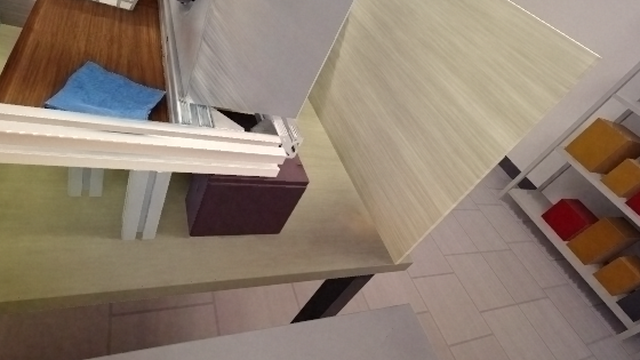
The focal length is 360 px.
the spot at (109,8) or the spot at (66,340) in front:
the spot at (109,8)
the spot at (56,325) range from camera:
39 inches
closer one (the spot at (455,353), the spot at (392,74)):
the spot at (392,74)
the spot at (429,261) depth estimate:
73 inches
Distance (the spot at (455,353), the spot at (336,141)):
46 inches
the spot at (429,261) / the spot at (109,8) distance:
67 inches
